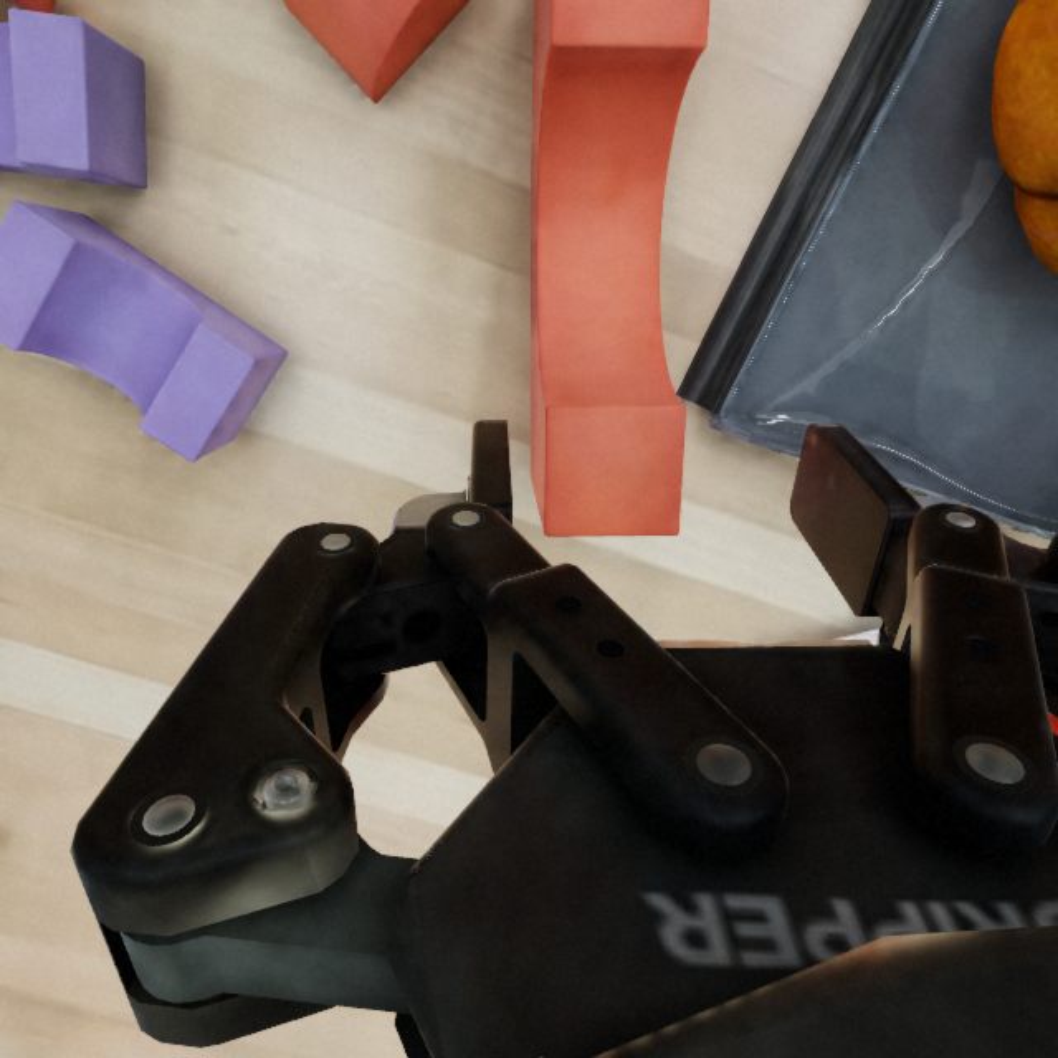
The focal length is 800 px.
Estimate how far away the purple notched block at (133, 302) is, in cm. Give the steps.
Actual span ~ 4.0 cm
Edge pixels: (91, 372), (158, 264)
Span in pixels = sqrt((158 - 91)**2 + (372 - 264)**2) = 127 px
Depth = focal length * actual span / span in pixels = 800 * 4.0 / 127 = 25.2 cm
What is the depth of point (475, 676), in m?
0.120
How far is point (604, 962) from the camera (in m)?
0.062
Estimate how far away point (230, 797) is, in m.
0.072
